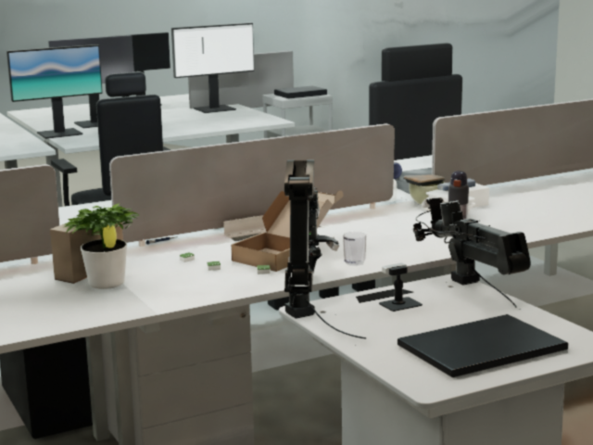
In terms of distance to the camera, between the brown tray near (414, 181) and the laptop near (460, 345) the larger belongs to the brown tray.
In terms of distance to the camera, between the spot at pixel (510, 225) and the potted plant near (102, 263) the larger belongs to the spot at pixel (510, 225).
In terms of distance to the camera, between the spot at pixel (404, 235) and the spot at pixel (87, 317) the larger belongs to the spot at pixel (404, 235).
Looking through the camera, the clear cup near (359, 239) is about 3.45 m away.
